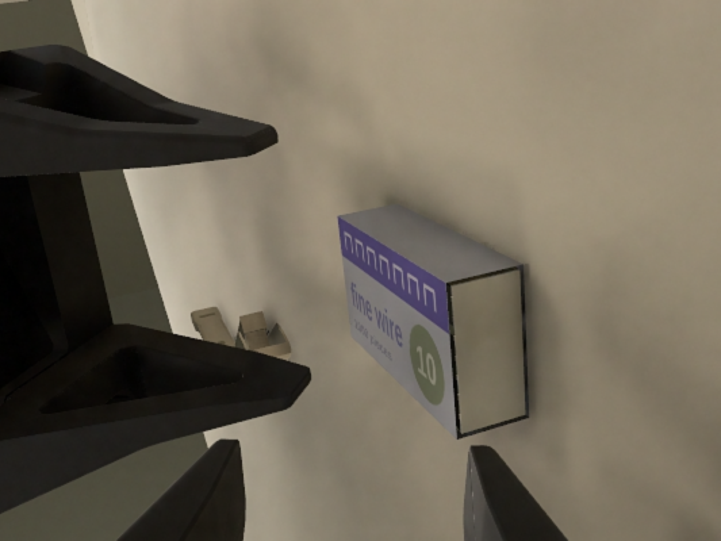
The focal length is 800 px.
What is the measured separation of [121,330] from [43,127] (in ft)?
0.286

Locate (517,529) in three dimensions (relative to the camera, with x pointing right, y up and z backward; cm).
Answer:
(1.6, -2.7, -8.4)

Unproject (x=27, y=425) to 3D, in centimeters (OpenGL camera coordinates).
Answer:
(-7.4, -3.4, -17.4)

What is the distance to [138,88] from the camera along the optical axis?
0.599ft

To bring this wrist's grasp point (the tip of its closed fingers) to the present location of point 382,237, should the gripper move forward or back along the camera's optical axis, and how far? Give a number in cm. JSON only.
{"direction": "forward", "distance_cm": 3.9}

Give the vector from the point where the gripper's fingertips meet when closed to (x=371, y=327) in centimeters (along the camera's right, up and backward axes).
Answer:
(0.3, 1.7, -5.2)

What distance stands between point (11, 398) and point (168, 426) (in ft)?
0.156

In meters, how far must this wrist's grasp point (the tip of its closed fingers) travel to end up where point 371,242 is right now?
0.054

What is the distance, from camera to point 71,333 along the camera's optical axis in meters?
0.214

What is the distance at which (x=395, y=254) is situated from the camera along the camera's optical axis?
0.468ft

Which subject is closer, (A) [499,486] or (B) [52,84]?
(A) [499,486]

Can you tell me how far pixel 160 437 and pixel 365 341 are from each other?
49 millimetres

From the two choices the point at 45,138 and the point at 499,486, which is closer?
the point at 499,486

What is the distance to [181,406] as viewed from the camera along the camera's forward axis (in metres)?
0.171

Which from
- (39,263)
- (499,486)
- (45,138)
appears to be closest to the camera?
(499,486)

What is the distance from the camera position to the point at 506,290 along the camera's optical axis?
130 millimetres

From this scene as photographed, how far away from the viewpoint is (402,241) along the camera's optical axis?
148 mm

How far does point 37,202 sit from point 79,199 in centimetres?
1.6

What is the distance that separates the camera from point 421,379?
0.144m

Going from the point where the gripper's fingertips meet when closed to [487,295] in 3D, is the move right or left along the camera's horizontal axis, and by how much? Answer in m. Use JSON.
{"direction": "right", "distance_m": 0.021}

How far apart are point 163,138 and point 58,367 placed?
8.4 cm

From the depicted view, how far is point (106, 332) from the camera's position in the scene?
0.737 ft

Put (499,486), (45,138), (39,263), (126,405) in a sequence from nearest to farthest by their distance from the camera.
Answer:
(499,486) < (45,138) < (126,405) < (39,263)

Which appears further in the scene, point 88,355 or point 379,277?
point 88,355

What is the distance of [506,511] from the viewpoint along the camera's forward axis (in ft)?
0.287

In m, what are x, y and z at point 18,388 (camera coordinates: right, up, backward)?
(-0.085, -0.029, -0.195)
